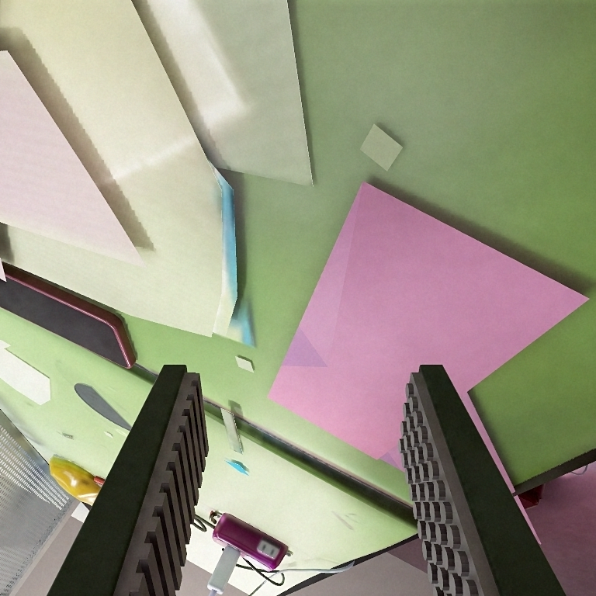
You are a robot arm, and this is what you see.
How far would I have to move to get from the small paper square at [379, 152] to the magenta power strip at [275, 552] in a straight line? approximately 64.3 cm
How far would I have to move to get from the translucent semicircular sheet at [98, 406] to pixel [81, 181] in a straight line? approximately 39.1 cm
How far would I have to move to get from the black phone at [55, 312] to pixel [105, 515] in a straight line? approximately 35.4 cm
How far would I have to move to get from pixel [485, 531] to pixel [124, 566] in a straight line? approximately 4.9 cm
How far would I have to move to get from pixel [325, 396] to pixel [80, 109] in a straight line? approximately 20.3 cm
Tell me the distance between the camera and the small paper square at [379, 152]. approximately 16.6 cm
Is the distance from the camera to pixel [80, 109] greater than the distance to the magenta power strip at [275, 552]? nope
